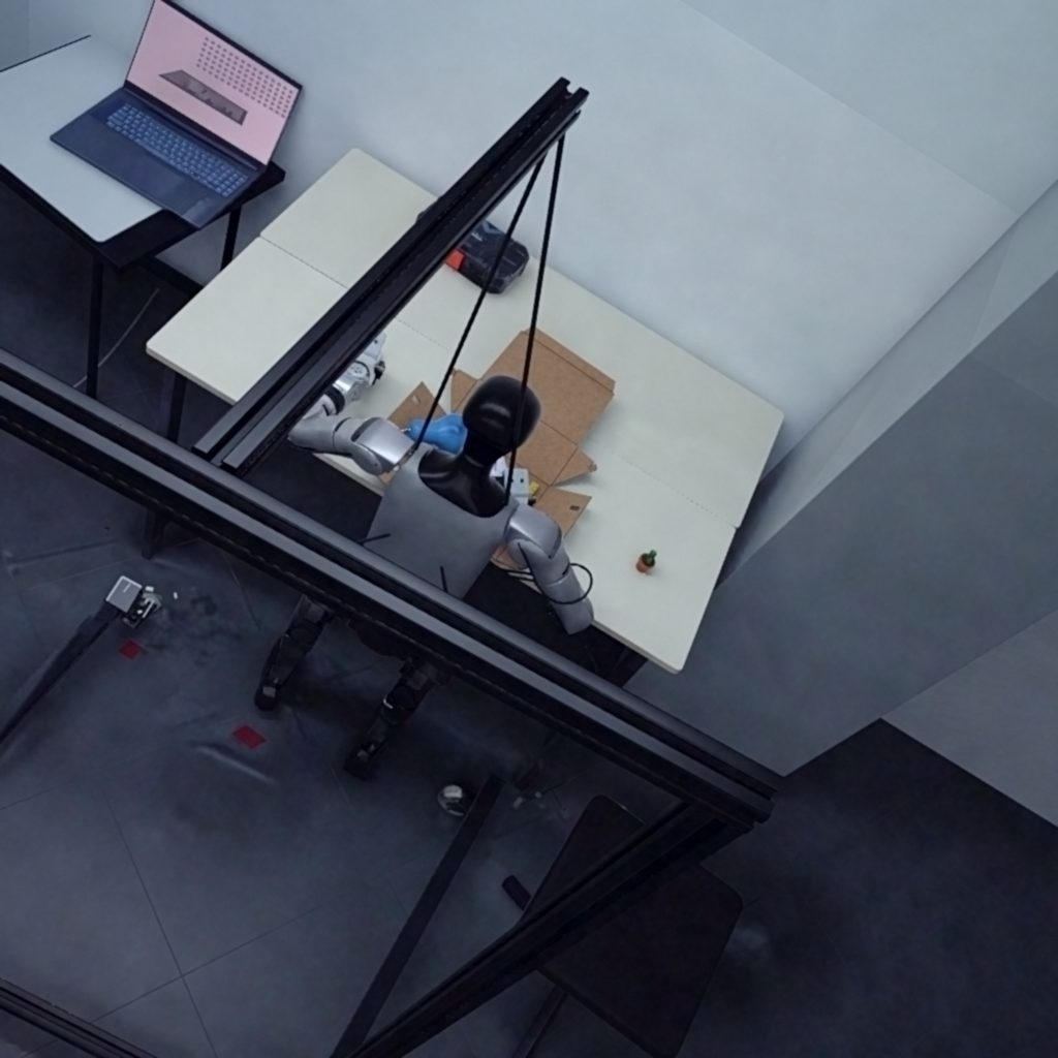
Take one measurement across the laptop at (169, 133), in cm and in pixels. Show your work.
Real size ≈ 43.0 cm
Opposite edges: (133, 190), (232, 39)
Size in pixels = sqrt((232 - 133)^2 + (190 - 39)^2) = 181 px
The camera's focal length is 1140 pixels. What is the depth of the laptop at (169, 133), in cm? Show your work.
Depth = focal length * real size / size in pixels = 1140 * 43.0 / 181 = 270.8 cm
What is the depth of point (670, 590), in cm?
229.0
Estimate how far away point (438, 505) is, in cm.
180.9
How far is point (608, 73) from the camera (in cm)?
231.5
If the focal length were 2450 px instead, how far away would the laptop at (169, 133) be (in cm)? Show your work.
Depth = focal length * real size / size in pixels = 2450 * 43.0 / 181 = 582.0 cm
